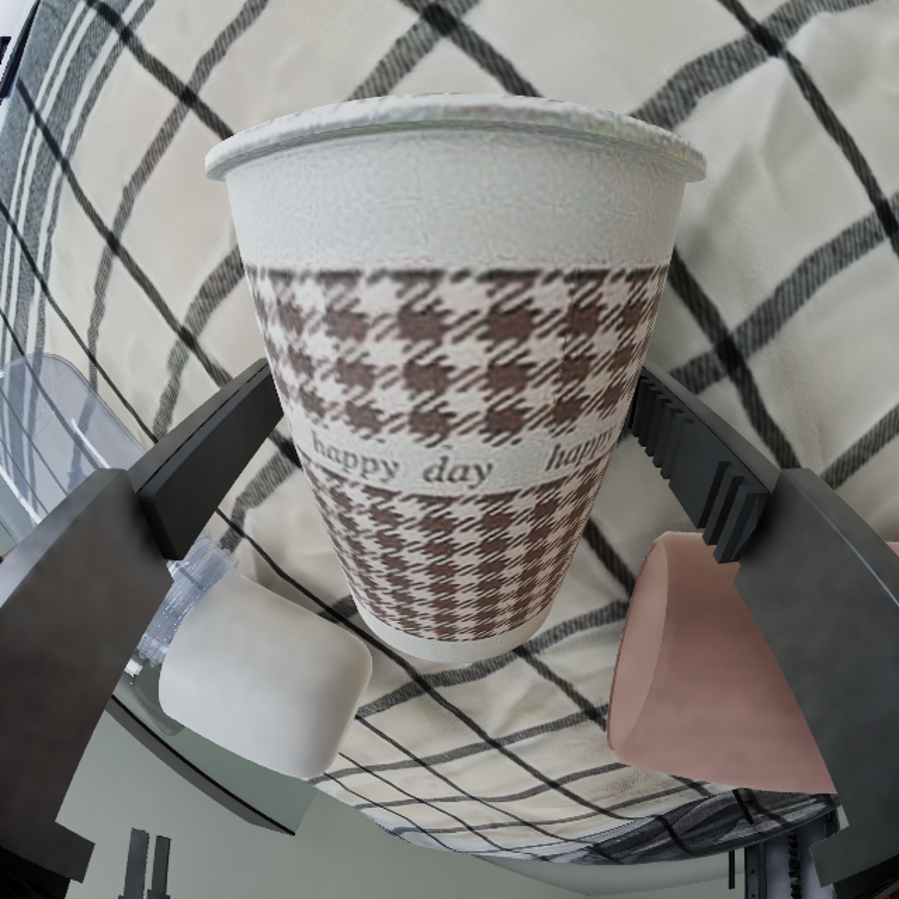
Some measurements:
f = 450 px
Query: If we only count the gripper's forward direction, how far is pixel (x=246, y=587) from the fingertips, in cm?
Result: 1.2 cm.
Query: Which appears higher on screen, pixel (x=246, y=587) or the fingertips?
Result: The fingertips.
